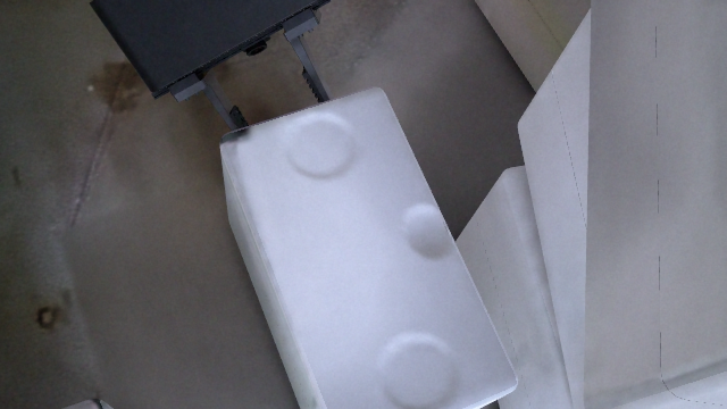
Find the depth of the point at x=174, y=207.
677 mm
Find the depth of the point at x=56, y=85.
704 mm
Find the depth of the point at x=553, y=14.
672 mm
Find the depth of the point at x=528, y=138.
539 mm
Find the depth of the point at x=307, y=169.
537 mm
